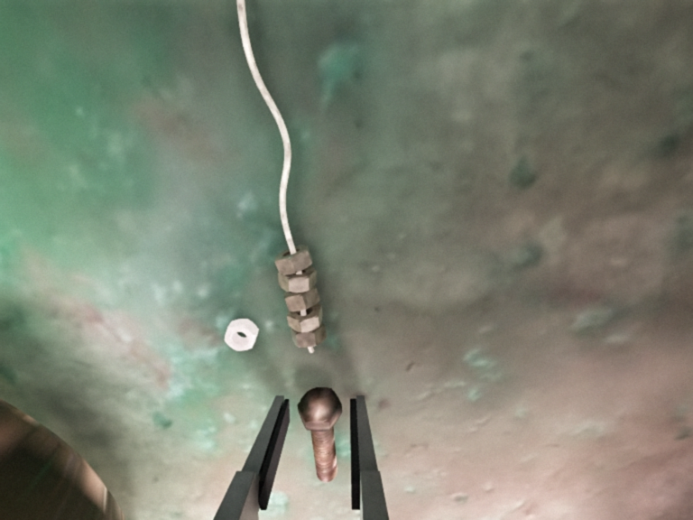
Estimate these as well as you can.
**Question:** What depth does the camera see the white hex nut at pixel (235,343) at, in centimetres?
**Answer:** Looks like 13 centimetres.

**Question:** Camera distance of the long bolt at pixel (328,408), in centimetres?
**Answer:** It's 14 centimetres away.

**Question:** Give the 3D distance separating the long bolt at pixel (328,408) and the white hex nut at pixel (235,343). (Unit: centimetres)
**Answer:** I'd say 5 centimetres.

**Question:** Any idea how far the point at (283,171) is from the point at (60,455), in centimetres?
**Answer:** It's about 17 centimetres.

